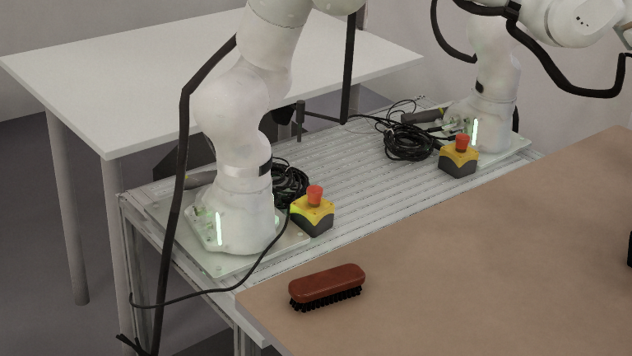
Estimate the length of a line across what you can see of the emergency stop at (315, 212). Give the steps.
True span ~ 9.8 cm
Edges: (300, 197), (330, 228)
Span in the image = sqrt((330 - 300)**2 + (228 - 197)**2) = 43 px
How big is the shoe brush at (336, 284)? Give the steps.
True span ~ 13.7 cm
Edges: (290, 298), (365, 276)
Span in the image = sqrt((365 - 290)**2 + (298 - 276)**2) = 78 px
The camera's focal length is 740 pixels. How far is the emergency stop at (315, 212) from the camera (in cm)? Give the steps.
Distance from the camera = focal length * true span / span in the image = 740 * 9.8 / 43 = 168.7 cm
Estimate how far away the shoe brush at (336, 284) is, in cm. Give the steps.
Distance from the camera = focal length * true span / span in the image = 740 * 13.7 / 78 = 130.0 cm
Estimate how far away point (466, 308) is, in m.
1.28
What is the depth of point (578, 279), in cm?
136.3
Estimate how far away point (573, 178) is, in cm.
168.5
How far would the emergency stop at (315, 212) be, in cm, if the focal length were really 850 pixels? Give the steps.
Distance from the camera = focal length * true span / span in the image = 850 * 9.8 / 43 = 193.7 cm
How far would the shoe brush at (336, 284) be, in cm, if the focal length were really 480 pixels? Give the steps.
Distance from the camera = focal length * true span / span in the image = 480 * 13.7 / 78 = 84.3 cm
